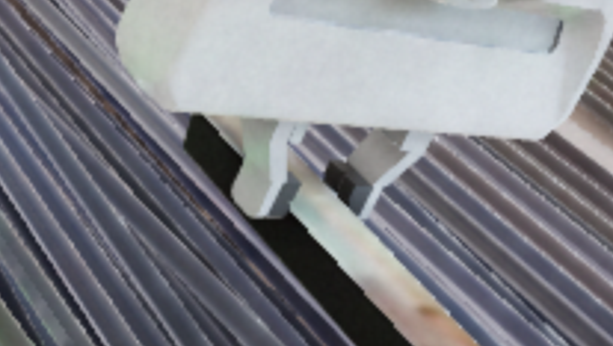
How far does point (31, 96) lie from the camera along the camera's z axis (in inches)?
28.24

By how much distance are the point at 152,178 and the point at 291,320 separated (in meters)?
0.102

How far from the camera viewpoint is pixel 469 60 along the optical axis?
0.589m

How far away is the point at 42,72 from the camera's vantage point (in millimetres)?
772

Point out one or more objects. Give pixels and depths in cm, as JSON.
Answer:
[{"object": "flat rectangular bar", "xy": [347, 267], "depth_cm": 57.3}]

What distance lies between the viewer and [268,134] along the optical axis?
56.7 centimetres

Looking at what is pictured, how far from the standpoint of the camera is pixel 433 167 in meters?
0.771

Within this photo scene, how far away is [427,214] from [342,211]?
5.63 inches

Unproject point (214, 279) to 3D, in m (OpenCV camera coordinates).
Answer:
(-0.036, 0.042, 0.638)

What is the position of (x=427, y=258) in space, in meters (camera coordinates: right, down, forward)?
(0.050, 0.036, 0.676)

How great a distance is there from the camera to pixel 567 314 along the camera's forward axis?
0.703 m

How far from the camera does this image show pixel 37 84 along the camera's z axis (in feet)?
2.470

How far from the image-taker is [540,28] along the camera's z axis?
1.986ft
